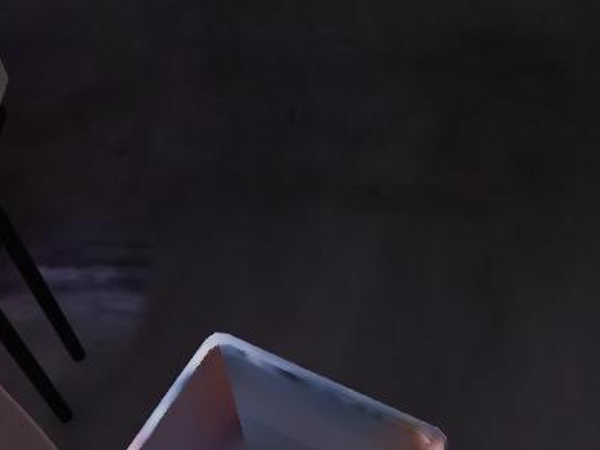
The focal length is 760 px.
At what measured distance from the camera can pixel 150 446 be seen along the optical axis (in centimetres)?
50.0

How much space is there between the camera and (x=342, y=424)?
54.6 centimetres

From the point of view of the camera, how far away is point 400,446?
1.714ft

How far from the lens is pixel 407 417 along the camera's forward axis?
0.497 m

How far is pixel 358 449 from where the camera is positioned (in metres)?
0.569

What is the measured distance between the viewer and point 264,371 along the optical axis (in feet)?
1.770

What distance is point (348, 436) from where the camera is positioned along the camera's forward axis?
559 millimetres

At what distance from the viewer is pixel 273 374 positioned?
535 millimetres
